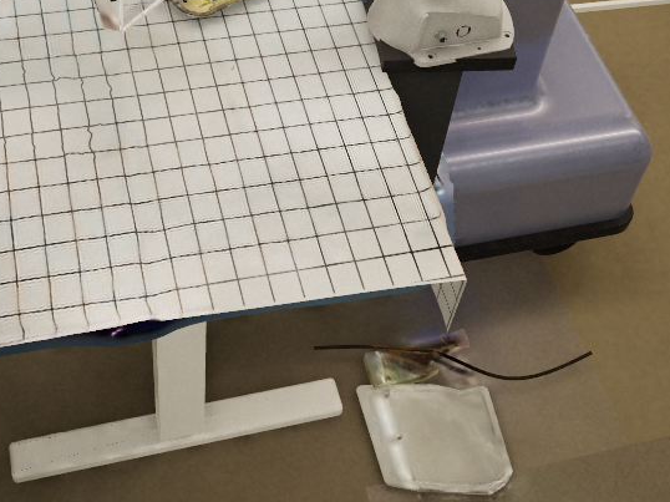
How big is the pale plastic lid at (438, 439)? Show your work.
True span ≈ 24.6 cm
Edges: (371, 439), (503, 439)
Span in pixels = 503 − 371 = 132 px
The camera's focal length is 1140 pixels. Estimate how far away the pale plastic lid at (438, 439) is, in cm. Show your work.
Depth = focal length × true span ÷ span in pixels = 1140 × 24.6 ÷ 132 = 212.5 cm
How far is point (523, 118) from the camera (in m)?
2.146
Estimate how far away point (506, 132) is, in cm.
211.8
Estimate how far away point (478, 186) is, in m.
2.057
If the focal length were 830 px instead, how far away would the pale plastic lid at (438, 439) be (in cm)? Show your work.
Depth = focal length × true span ÷ span in pixels = 830 × 24.6 ÷ 132 = 154.7 cm
